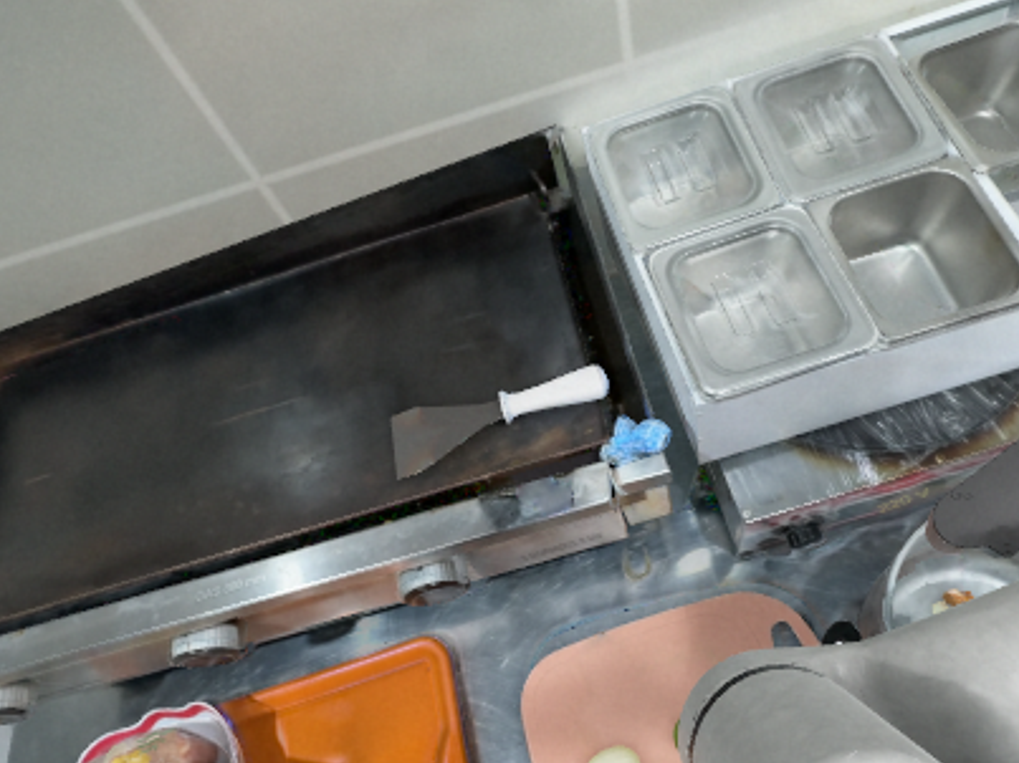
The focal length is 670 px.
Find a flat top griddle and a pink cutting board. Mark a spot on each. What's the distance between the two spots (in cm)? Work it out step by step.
Flat top griddle: pixel (92, 554), depth ≈ 71.6 cm
Pink cutting board: pixel (570, 716), depth ≈ 76.4 cm
Gap in the image plane ≈ 54.3 cm
Depth gap = 76.4 - 71.6 = 4.8 cm
Total distance = √(gap in the image plane² + depth gap²) = √(54.3² + 4.8²) = 54.5 cm
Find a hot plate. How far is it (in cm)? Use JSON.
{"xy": [901, 468], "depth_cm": 70.5}
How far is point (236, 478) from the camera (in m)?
0.728
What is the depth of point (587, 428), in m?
0.679
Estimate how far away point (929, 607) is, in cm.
75.1
